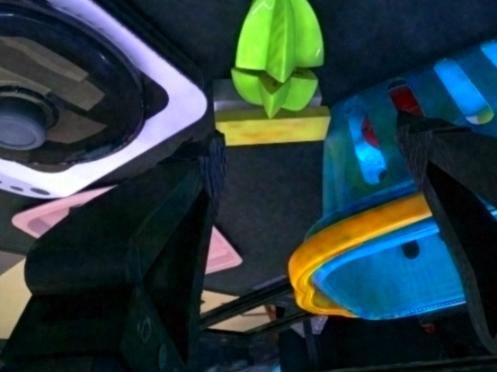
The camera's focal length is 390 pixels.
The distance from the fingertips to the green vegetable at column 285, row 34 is 3 inches.
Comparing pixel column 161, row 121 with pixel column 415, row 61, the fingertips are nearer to pixel column 161, row 121.
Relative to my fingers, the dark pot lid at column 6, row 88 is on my left.
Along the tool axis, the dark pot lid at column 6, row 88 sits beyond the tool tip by 2 inches.
